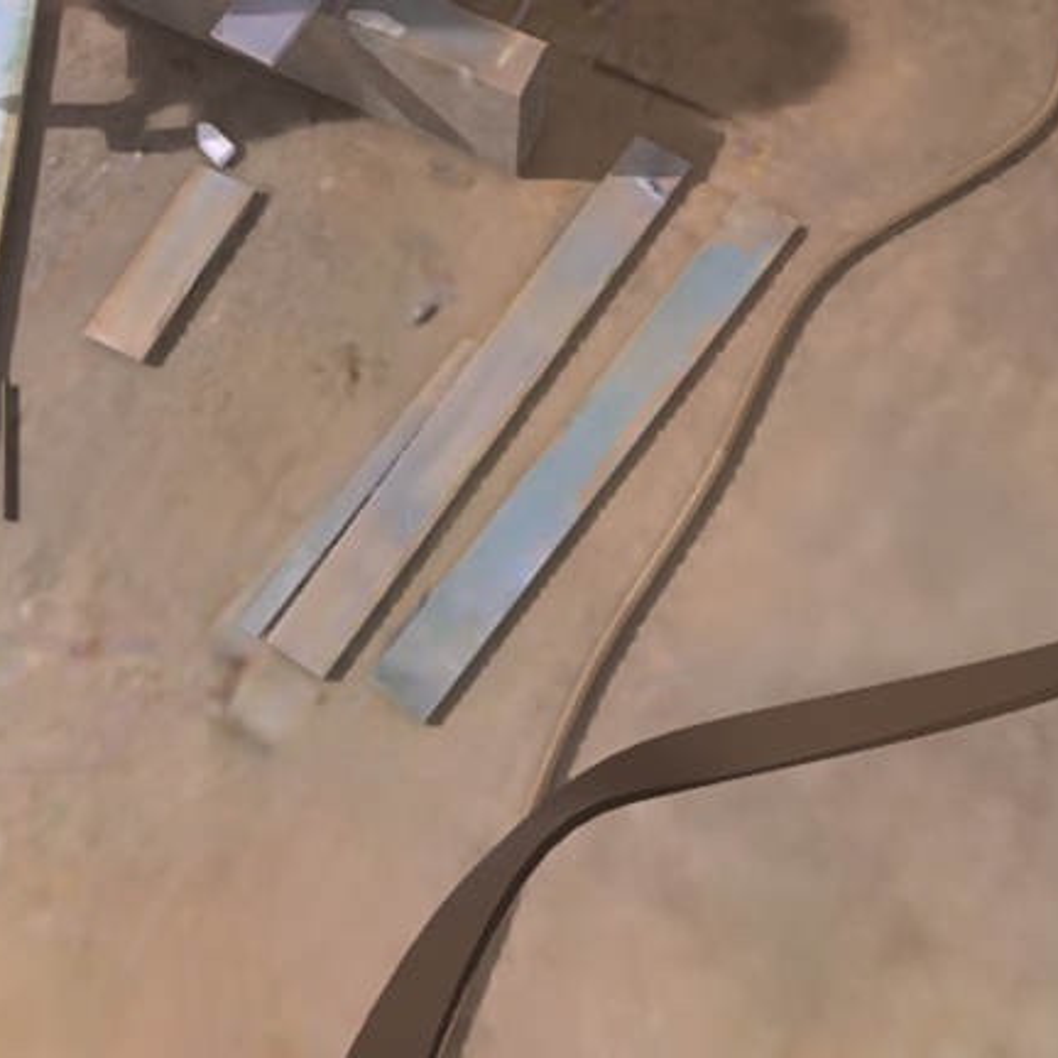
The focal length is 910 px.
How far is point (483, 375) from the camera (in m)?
0.654
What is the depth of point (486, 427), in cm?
64.6
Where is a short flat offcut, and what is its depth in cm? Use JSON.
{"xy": [118, 317], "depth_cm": 67.2}
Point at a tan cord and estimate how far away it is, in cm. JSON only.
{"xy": [559, 740], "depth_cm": 59.7}
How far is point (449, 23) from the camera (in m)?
0.617
